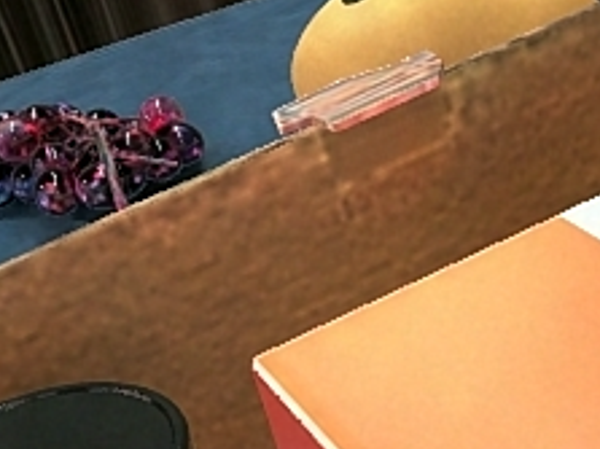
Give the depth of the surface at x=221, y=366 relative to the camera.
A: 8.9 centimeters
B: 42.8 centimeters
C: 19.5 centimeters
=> B
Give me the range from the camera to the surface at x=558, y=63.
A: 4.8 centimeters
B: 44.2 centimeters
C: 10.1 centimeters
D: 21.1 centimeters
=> B
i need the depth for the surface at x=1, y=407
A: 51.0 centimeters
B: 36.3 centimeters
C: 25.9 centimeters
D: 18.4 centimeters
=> B
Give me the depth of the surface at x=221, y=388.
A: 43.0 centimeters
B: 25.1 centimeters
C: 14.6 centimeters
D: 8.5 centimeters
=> A
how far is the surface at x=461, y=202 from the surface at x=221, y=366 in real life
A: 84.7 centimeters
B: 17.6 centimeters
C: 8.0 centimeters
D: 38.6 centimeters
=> C
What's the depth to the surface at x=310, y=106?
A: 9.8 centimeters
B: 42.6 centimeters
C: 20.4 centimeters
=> B
